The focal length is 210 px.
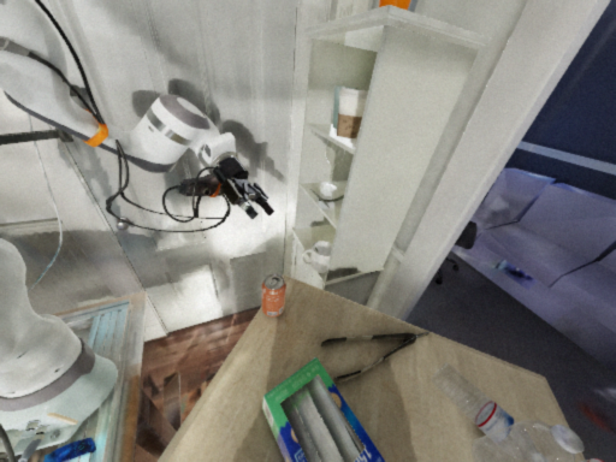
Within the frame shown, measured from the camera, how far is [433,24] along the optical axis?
0.431 meters

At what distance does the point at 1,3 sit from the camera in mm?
239

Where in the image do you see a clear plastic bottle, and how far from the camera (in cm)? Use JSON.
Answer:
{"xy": [496, 420], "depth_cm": 43.3}

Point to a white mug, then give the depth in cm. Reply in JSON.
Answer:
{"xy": [320, 260], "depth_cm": 81.0}

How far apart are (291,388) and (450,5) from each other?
1.041 m

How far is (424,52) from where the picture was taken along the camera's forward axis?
0.474 metres

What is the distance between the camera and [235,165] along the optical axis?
0.530 metres

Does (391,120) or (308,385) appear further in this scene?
(391,120)

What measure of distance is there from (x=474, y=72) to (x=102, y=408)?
4.037 ft

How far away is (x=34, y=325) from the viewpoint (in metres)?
0.327

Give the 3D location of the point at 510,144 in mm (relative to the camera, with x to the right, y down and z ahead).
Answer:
(496, -210, 526)

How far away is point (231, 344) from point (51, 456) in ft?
3.421

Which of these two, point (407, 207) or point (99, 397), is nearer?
point (99, 397)

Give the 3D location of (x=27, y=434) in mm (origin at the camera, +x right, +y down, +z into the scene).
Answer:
(-549, 398, 420)

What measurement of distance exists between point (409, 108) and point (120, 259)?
1.290 meters

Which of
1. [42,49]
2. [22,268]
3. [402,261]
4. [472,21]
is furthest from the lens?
[402,261]

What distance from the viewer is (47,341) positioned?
36.4cm

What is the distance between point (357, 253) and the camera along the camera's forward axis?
81.8 centimetres

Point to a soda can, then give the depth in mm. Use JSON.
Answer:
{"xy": [277, 298], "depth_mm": 563}

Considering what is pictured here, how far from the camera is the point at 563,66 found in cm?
44.2
